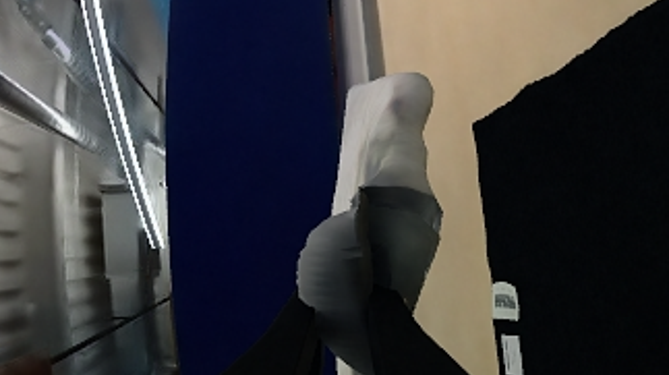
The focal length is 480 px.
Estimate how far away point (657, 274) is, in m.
0.233
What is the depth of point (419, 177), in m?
0.094
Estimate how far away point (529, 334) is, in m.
0.385
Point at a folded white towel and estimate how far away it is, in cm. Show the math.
Position in the image: (398, 191)
Edge pixels: (298, 263), (419, 293)
Size in the image = sqrt((419 - 298)**2 + (293 - 263)**2) = 125 px
Physical size ~ 2.4 cm
Distance from the camera = focal length * physical size / size in the image = 480 * 2.4 / 125 = 9.2 cm
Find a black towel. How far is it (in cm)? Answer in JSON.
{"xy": [589, 305], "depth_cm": 29.9}
